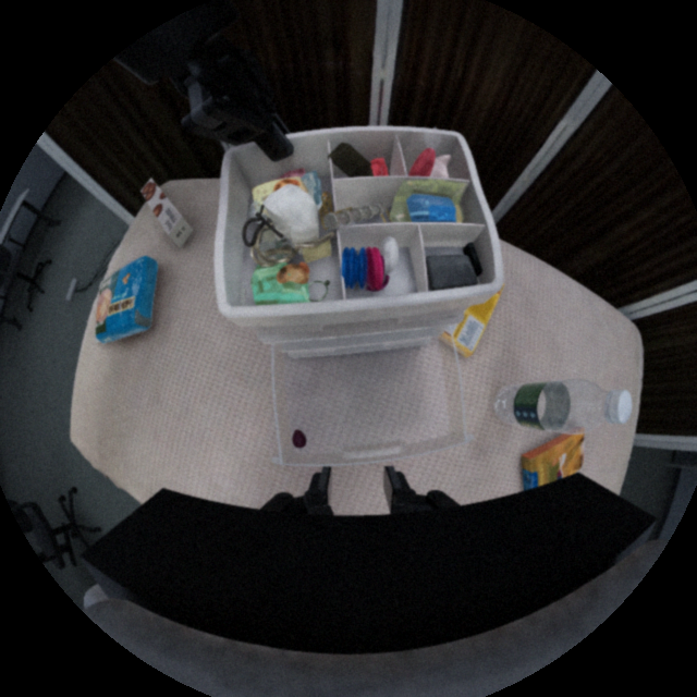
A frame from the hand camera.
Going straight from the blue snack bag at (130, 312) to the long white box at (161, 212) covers twenty-two centimetres.
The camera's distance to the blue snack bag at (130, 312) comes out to thirty-four centimetres.
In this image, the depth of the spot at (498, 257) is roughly sixteen centimetres.
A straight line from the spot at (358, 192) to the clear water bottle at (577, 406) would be twenty-eight centimetres long.
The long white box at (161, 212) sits thirty-eight centimetres from the camera.
